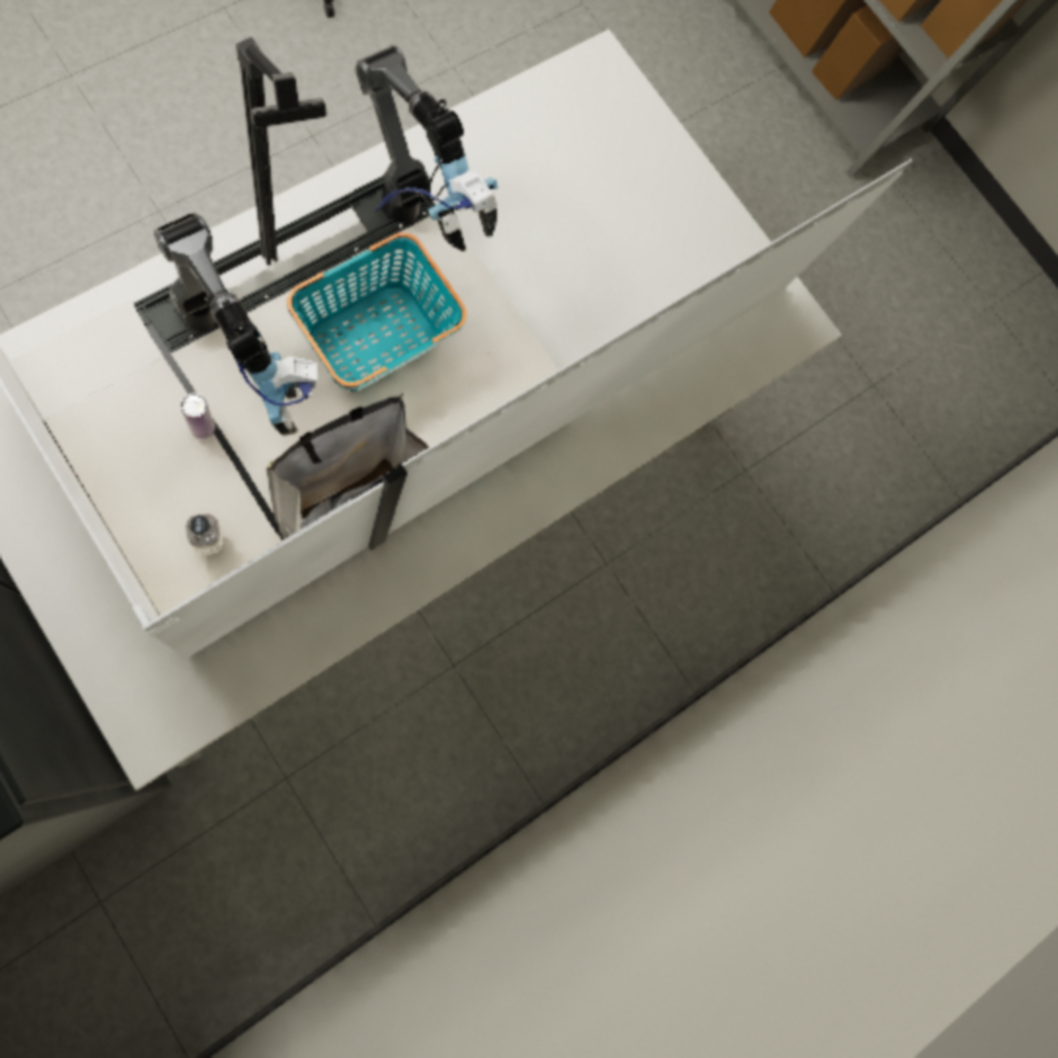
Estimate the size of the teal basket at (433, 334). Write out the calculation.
Real span ≈ 34.7 cm
Opposite edges: (312, 347), (441, 273)
Apparent span = √((441 − 312)² + (347 − 273)²) = 149 px
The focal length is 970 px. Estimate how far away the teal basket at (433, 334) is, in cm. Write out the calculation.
Distance from the camera = focal length × real span / apparent span = 970 × 34.7 / 149 = 225.9 cm
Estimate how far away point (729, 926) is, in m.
1.347
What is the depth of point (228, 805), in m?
2.804
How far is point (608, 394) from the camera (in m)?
2.406
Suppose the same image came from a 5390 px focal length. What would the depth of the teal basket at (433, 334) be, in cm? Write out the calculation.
Distance from the camera = focal length × real span / apparent span = 5390 × 34.7 / 149 = 1255.3 cm
